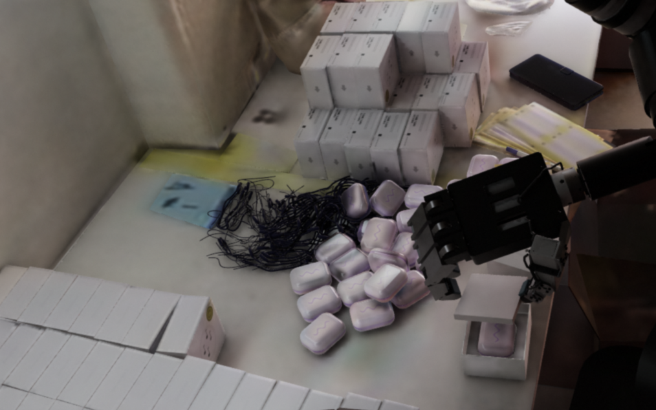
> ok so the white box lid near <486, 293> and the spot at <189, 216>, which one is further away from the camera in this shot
The spot at <189, 216>
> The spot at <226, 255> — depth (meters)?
1.40 m
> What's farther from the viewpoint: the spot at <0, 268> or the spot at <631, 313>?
The spot at <631, 313>
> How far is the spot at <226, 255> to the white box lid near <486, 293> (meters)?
0.45 m
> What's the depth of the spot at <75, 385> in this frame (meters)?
1.17 m
